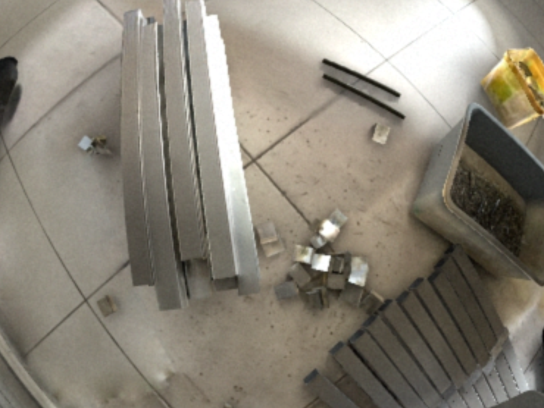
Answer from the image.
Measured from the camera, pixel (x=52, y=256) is 0.354 meters away.
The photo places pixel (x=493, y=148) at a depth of 0.380 meters.
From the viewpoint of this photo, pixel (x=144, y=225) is 0.265 meters away.
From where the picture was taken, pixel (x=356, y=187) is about 0.412 meters away.
